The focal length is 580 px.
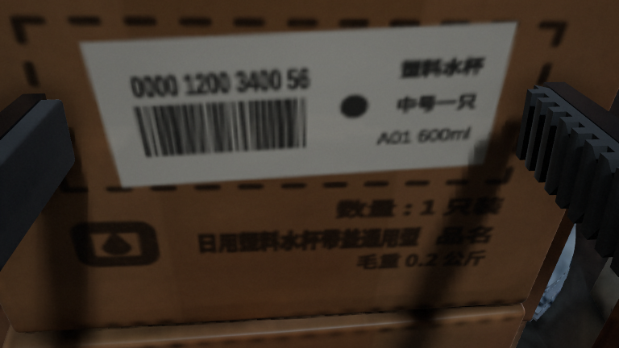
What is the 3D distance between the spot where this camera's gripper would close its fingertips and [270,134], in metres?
0.011

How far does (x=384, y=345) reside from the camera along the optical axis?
0.151 m

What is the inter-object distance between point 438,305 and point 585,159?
7.8cm

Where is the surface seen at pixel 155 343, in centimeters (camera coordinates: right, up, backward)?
(-3.7, -4.1, -14.0)

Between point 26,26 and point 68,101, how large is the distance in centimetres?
1.4

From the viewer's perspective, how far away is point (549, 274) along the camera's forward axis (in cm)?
39.8

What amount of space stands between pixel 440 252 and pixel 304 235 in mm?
33

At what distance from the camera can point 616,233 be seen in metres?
0.071

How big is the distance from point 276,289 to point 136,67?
6.4 centimetres

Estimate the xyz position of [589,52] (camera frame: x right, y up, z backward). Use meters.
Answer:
(0.049, 0.021, -0.102)

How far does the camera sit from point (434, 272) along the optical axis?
0.138 meters

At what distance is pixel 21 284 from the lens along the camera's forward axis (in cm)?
12.7

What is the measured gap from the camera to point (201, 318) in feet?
0.463

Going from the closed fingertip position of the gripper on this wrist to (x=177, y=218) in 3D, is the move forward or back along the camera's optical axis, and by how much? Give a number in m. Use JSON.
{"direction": "forward", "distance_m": 0.021}

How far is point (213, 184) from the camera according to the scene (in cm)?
11.3

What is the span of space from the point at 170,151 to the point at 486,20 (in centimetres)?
6.0

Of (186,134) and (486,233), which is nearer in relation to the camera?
(186,134)

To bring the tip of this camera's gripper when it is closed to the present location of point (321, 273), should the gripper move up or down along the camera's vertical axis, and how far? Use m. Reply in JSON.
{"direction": "down", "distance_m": 0.031}

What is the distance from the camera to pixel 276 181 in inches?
4.51

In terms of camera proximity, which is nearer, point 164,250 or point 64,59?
point 64,59

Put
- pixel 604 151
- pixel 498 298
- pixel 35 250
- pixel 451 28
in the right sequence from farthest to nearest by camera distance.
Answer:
1. pixel 498 298
2. pixel 35 250
3. pixel 451 28
4. pixel 604 151

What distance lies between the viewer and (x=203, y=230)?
122 mm

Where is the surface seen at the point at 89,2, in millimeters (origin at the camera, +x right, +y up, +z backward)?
(-34, 26, -88)

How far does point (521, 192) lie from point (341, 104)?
1.83 inches

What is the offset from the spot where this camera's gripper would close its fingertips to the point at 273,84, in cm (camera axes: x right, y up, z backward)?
(-0.5, 0.7, -0.3)

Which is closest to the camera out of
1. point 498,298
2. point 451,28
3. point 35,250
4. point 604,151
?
point 604,151

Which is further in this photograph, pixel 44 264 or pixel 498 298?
pixel 498 298
